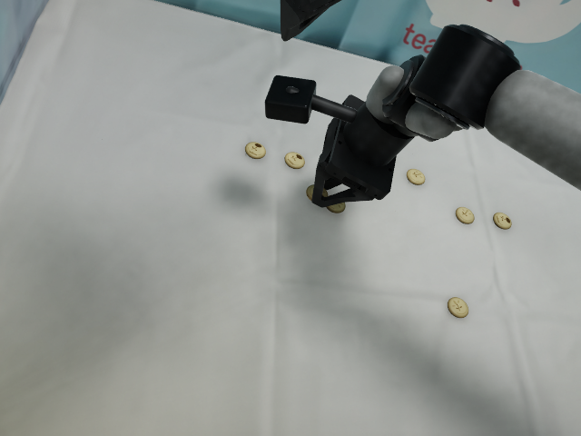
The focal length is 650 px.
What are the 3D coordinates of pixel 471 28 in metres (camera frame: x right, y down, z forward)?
(0.129, -0.135, 0.463)

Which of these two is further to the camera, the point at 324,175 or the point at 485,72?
the point at 324,175

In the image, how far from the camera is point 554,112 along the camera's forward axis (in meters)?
0.444

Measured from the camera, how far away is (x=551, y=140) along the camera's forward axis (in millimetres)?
447

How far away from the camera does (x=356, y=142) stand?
1.996 feet

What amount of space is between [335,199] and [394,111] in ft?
0.565

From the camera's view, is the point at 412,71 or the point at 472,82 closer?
the point at 472,82

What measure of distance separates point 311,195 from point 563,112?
0.312m

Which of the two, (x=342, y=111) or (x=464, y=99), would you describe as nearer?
(x=464, y=99)

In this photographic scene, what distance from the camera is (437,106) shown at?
472 mm

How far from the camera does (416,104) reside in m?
0.512

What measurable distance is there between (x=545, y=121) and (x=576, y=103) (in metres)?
0.024

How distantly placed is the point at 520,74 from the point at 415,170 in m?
0.352

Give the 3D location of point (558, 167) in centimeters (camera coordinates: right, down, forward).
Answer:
(18.8, -3.5, 45.5)

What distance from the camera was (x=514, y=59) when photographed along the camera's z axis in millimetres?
458

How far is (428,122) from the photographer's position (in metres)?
0.485

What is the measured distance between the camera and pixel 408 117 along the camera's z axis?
1.701 feet

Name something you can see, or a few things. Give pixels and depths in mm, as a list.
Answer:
- beige disc (254, 153): 750 mm
